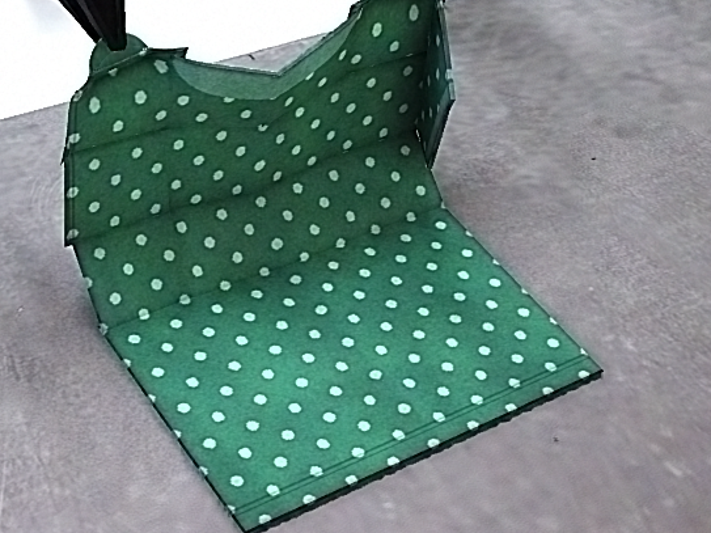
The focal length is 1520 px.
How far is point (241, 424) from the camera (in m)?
1.08
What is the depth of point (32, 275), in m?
1.17
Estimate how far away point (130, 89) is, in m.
1.08
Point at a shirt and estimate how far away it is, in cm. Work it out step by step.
Pixel: (288, 307)
Edges: (232, 65), (398, 464)
Size in the image = sqrt((398 - 232)**2 + (464 - 65)**2) = 432 px
True size ~ 31.1 cm
Depth = focal length * true size / size in the image = 1520 * 31.1 / 432 = 109.4 cm
